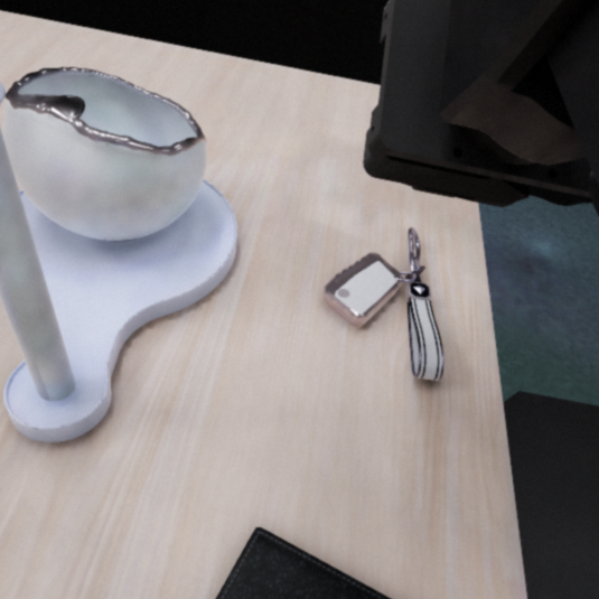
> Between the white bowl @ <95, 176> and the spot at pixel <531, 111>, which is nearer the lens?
The spot at pixel <531, 111>
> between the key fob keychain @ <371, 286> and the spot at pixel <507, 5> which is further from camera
The key fob keychain @ <371, 286>
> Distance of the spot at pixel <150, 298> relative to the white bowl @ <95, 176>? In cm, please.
Approx. 8.5 centimetres
